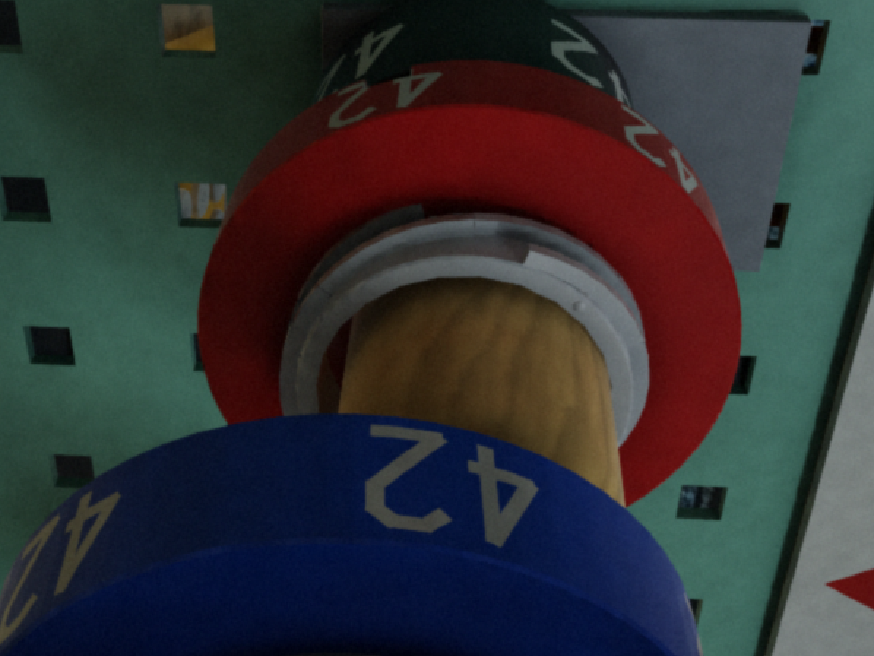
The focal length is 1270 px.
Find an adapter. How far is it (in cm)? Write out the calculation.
Position in the image: (673, 311)
Edge pixels: (225, 213), (740, 319)
Size in the image = sqrt((740 - 225)^2 + (319 - 213)^2) = 526 px
Actual size: about 6.0 cm
Depth = focal length * actual size / size in the image = 1270 * 6.0 / 526 = 14.5 cm
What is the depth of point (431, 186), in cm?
13.8
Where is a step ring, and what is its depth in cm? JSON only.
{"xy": [199, 561], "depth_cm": 8.3}
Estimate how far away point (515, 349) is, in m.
0.13
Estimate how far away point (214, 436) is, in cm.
9.2
